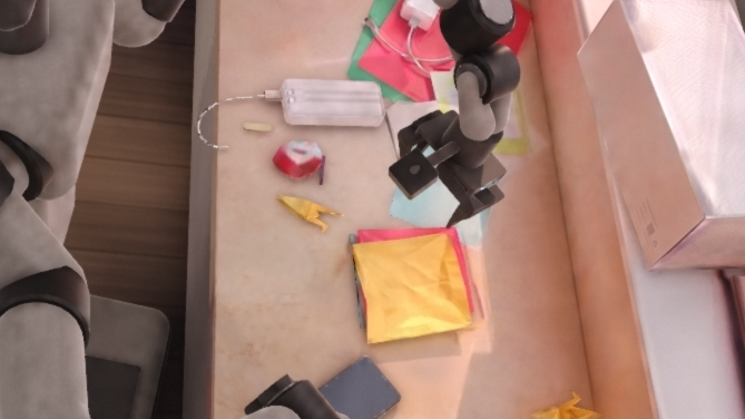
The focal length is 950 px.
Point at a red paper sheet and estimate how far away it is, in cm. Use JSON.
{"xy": [392, 66], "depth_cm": 149.9}
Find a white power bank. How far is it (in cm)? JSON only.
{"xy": [337, 99], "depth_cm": 141.0}
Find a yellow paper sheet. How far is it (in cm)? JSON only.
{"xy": [421, 280], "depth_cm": 133.3}
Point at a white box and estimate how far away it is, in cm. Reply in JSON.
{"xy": [689, 100], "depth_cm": 119.9}
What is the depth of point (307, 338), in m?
1.266
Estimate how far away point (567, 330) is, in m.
1.377
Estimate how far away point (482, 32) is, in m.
0.994
